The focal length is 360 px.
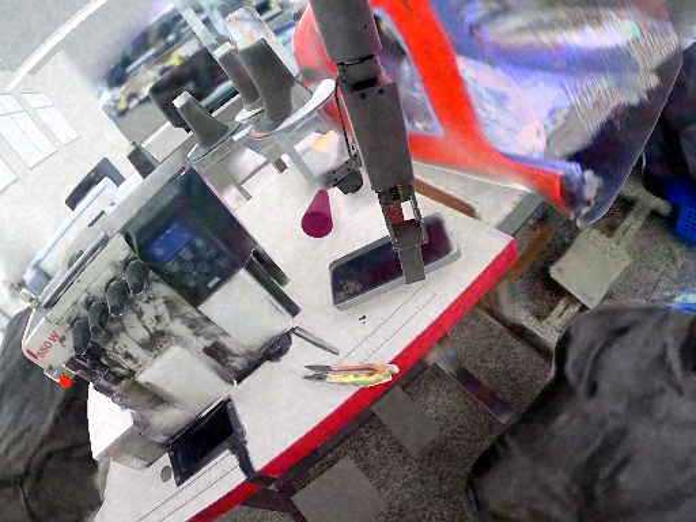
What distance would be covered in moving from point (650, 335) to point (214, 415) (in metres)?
0.783

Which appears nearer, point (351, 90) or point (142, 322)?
point (351, 90)

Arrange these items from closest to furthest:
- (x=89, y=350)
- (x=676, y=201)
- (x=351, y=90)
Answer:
(x=351, y=90), (x=89, y=350), (x=676, y=201)

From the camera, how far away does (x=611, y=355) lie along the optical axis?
0.519m

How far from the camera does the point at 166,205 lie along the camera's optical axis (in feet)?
1.029

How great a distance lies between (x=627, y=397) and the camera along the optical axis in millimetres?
471

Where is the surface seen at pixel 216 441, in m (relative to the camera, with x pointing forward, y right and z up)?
(0.454, -0.194, -0.266)

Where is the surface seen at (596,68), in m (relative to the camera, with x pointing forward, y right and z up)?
(0.282, 0.271, 0.210)

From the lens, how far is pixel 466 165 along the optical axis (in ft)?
1.453

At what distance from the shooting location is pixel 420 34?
31.4 cm

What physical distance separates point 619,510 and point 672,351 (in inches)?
12.31

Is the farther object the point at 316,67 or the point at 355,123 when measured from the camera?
the point at 316,67

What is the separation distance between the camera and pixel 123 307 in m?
0.294

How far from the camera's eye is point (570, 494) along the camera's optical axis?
0.421 m

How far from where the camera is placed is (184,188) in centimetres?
31.7

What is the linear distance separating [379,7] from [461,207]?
0.895 feet

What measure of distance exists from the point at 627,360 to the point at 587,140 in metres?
0.462

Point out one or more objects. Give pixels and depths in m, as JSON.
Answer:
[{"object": "white topped block", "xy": [106, 434], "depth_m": 0.350}, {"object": "black smartphone", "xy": [354, 275], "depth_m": 0.434}, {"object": "thread stand", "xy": [325, 93], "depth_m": 0.388}, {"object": "grey rectangular plate", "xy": [356, 494], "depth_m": 0.867}]
